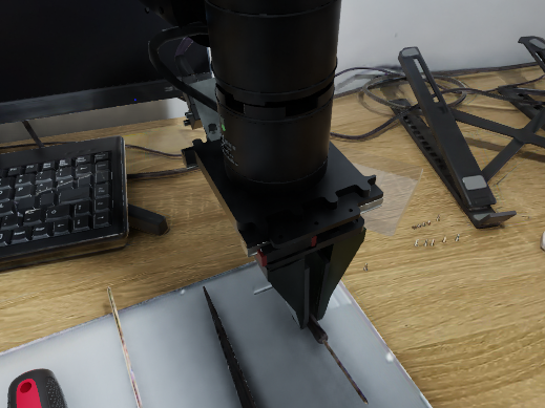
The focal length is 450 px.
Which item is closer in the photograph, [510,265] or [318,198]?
[318,198]

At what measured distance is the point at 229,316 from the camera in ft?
1.018

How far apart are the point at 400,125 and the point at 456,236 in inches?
7.38

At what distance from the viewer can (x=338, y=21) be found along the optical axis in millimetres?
187

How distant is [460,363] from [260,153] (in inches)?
8.34

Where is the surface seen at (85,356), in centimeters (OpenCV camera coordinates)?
(-12.3, 10.0, 29.0)

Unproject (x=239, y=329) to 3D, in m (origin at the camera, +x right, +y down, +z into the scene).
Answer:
(-0.022, 0.086, 0.302)

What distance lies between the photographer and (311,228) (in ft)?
0.731

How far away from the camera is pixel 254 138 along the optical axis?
207 mm

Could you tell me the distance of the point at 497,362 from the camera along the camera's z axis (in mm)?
306

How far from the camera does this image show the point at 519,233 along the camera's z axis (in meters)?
0.398

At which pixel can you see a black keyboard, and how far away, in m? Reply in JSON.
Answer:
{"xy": [51, 195], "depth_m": 0.410}

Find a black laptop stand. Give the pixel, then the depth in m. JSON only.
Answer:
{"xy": [445, 129], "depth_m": 0.454}

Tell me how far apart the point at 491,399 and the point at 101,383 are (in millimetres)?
249

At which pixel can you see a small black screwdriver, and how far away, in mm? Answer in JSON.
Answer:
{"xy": [316, 333], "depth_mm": 277}

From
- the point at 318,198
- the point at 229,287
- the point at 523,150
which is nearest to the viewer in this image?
the point at 318,198

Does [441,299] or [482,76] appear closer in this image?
[441,299]

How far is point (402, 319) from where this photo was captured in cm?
33.5

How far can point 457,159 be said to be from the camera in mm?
433

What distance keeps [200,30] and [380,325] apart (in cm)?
23.7
